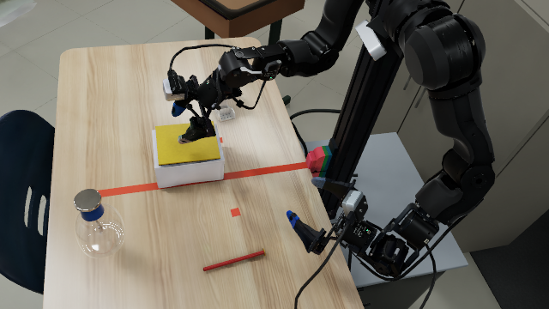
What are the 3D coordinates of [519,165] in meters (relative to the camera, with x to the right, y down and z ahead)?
(0.726, 0.031, 1.296)

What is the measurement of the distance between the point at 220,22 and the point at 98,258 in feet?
3.27

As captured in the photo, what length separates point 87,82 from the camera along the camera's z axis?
3.886ft

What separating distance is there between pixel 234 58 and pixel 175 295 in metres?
0.48

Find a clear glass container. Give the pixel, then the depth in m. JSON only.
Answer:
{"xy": [95, 239], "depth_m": 0.816}

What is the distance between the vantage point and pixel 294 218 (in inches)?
32.37

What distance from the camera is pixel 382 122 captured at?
192.5cm

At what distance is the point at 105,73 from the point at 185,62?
0.757 ft

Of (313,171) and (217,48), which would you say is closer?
(313,171)

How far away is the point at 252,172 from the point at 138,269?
13.66 inches

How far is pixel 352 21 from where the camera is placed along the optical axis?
2.998 feet

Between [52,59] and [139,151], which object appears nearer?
[139,151]

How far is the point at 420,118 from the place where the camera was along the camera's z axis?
163.7cm

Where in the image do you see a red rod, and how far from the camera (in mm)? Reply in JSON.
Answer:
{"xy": [245, 257], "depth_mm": 904}

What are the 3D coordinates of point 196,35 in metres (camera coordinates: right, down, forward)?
(-0.471, -0.721, 2.587)

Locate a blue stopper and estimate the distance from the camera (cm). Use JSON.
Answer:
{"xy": [91, 201], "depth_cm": 77.6}

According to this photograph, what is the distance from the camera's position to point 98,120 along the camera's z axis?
110.3 centimetres

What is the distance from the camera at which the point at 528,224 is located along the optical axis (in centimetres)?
172.0

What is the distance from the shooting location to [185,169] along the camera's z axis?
0.97 m

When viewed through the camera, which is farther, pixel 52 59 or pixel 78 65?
pixel 52 59

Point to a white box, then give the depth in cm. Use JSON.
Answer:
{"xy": [209, 173], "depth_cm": 100.2}
